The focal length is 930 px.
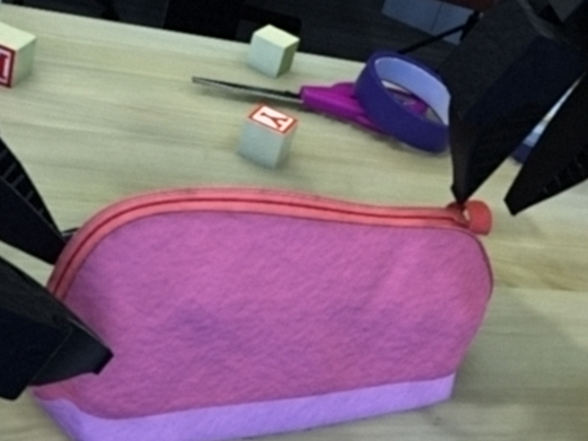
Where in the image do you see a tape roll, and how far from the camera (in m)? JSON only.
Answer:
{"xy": [403, 129], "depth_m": 0.693}

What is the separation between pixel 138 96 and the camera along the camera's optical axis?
654 mm

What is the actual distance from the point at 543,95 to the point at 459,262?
3.71 inches

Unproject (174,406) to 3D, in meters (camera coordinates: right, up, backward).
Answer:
(-0.051, -0.079, -0.395)

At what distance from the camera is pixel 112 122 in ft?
2.01

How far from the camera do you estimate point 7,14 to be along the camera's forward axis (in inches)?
27.60

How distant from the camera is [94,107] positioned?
0.62 metres

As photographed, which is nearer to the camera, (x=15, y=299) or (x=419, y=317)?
(x=15, y=299)

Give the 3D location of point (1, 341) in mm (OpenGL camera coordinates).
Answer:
(-87, -36, -280)

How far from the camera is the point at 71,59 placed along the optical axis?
0.67 m

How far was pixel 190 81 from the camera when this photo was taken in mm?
697

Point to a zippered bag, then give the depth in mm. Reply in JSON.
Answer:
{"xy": [230, 359], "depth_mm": 398}

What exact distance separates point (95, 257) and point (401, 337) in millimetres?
154

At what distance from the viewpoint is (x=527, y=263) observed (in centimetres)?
61.8

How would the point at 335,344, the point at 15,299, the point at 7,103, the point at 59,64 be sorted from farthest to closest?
the point at 59,64
the point at 7,103
the point at 335,344
the point at 15,299

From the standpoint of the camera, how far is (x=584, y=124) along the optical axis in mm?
428

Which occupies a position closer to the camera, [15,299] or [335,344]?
[15,299]

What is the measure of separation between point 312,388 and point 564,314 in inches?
8.82

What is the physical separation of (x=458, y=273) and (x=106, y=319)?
17.2cm
